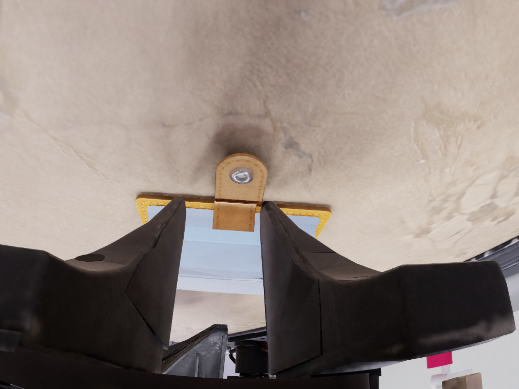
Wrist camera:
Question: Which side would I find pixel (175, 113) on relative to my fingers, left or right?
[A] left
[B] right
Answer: [A] left

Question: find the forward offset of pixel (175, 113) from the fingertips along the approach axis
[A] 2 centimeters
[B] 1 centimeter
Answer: [B] 1 centimeter

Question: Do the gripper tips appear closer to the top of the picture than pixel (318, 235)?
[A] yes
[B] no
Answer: [A] yes

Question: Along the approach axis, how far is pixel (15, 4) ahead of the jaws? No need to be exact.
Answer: 1 centimeter

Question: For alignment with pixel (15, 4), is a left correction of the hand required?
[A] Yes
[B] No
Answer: [A] Yes

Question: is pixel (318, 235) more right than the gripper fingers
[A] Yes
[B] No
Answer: [A] Yes

